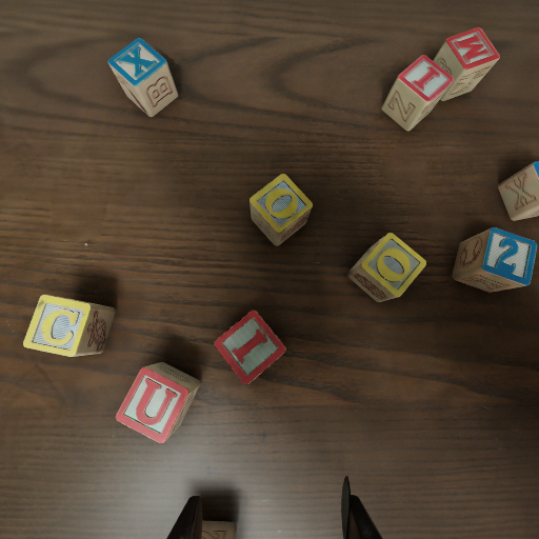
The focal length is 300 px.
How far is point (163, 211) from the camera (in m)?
0.21
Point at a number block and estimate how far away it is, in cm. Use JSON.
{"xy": [490, 250], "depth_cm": 18.1}
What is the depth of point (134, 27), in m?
0.25
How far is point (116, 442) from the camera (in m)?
0.18
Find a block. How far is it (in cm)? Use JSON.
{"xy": [385, 265], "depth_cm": 17.7}
